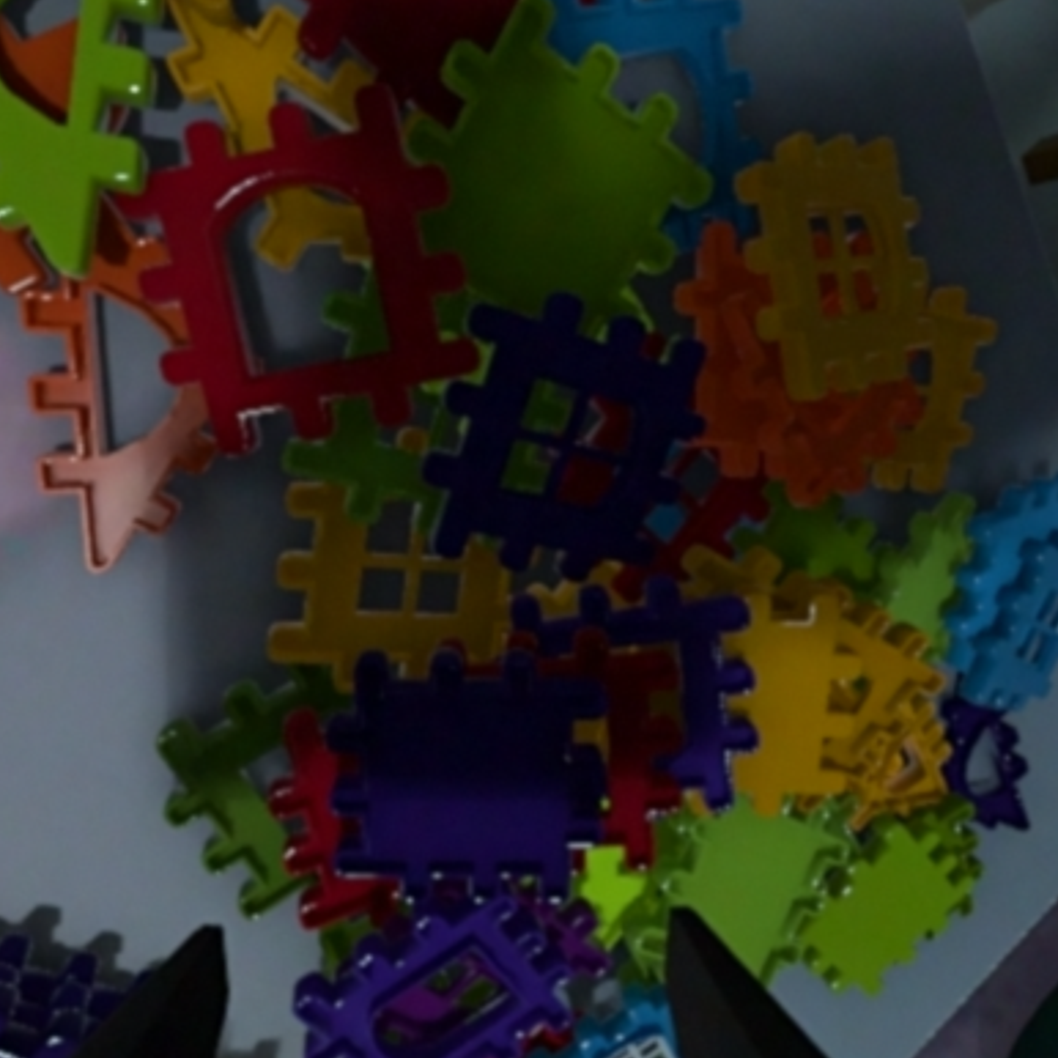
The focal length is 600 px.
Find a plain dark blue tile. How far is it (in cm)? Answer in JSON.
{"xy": [453, 779], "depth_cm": 12.0}
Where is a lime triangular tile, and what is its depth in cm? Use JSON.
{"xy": [37, 195], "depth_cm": 8.9}
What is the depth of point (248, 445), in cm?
10.4
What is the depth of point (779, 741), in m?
0.131
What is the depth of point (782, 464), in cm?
13.3
